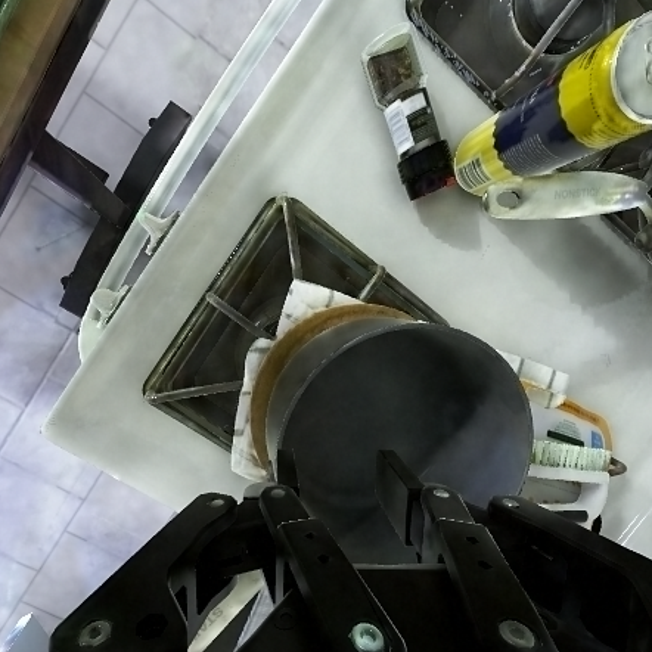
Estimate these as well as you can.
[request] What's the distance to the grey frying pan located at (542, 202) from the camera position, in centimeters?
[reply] 26.2 cm
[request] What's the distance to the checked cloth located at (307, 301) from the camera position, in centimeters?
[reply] 30.9 cm
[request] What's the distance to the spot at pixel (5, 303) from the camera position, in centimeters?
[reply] 102.4 cm
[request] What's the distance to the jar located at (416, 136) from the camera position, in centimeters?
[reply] 32.5 cm
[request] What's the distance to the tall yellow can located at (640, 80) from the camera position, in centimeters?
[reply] 24.0 cm
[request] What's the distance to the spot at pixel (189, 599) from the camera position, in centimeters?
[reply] 8.1 cm
